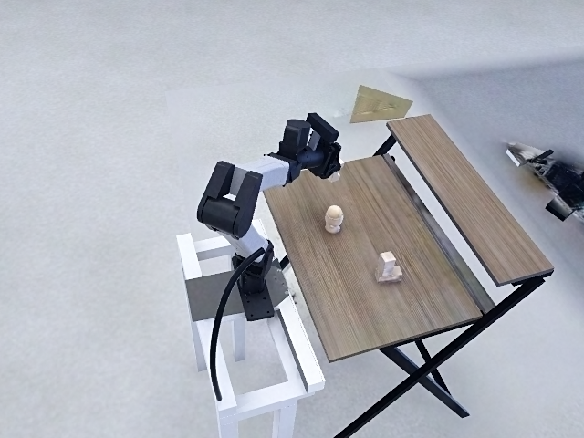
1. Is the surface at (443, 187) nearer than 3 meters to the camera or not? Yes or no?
Yes
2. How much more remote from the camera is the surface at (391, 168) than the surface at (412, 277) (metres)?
About 0.30 meters
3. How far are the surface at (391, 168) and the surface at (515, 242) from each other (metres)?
About 0.49 meters
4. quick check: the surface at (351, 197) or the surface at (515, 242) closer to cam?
The surface at (515, 242)
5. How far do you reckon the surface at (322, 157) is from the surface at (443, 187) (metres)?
About 0.35 meters
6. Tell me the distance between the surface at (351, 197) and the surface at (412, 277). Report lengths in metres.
About 0.32 meters
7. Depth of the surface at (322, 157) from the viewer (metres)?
About 1.28 meters
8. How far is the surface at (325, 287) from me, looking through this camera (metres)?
About 1.30 meters
